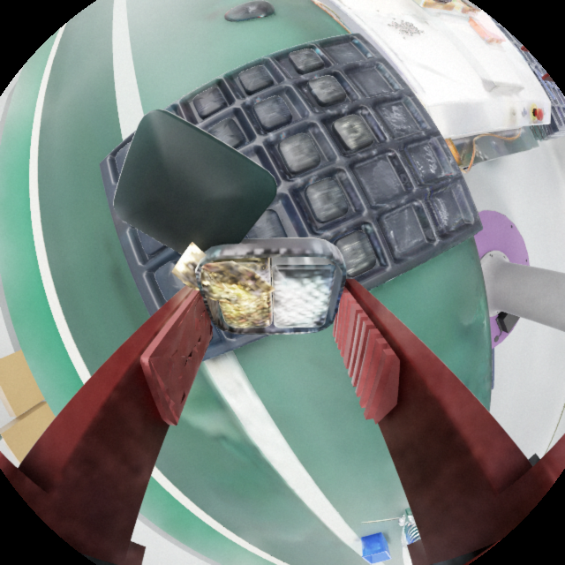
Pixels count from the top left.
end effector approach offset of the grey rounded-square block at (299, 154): 169 millimetres
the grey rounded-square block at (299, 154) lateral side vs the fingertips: Right
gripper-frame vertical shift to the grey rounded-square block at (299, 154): Up: 88 millimetres
